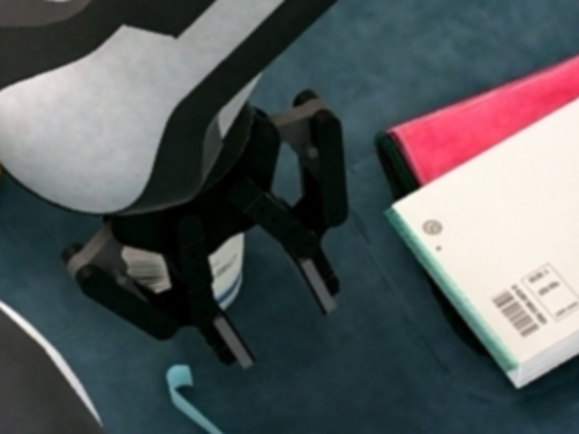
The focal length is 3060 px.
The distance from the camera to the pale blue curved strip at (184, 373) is 1.47 meters.
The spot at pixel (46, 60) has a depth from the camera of 1.06 meters.
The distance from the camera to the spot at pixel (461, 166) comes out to 1.51 meters.
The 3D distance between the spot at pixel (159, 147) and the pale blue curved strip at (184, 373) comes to 0.41 meters.
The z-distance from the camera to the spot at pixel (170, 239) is 1.32 meters.
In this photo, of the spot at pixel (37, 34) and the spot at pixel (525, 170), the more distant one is the spot at pixel (525, 170).
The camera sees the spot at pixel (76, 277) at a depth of 1.31 meters.
